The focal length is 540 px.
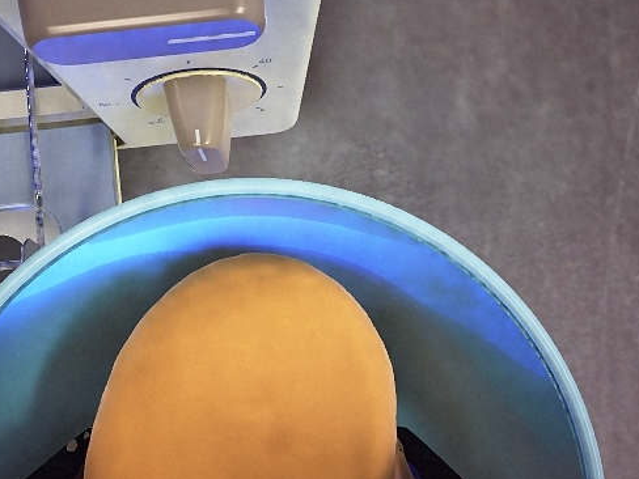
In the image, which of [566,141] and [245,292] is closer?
[245,292]

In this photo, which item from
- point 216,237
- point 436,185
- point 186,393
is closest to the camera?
point 186,393

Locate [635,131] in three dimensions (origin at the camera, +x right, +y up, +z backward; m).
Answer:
(0.133, 0.046, -0.247)

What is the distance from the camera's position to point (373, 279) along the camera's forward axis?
0.385 feet

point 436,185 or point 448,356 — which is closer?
point 448,356

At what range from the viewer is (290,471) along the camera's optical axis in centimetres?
8.2

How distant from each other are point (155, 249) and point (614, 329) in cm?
20.5

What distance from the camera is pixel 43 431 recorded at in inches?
4.37

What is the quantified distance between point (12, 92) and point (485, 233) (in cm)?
19.1

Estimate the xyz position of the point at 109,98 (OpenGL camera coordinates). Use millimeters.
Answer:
(-58, 39, -144)

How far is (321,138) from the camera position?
0.765 ft

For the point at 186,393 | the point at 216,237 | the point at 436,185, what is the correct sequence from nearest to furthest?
the point at 186,393, the point at 216,237, the point at 436,185

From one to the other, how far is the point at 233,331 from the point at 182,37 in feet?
0.147

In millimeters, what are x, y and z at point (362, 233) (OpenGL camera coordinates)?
(8, 1, -101)

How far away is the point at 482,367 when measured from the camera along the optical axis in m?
0.112

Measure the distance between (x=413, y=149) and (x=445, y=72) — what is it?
0.037 meters

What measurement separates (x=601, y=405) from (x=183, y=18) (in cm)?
23.0

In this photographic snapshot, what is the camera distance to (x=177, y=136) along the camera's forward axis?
135 millimetres

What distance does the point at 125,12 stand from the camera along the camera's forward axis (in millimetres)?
69

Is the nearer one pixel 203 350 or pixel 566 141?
pixel 203 350

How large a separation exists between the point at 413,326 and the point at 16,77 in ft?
0.562

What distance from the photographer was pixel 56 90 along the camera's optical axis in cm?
18.1

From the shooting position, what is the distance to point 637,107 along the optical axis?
0.815 feet
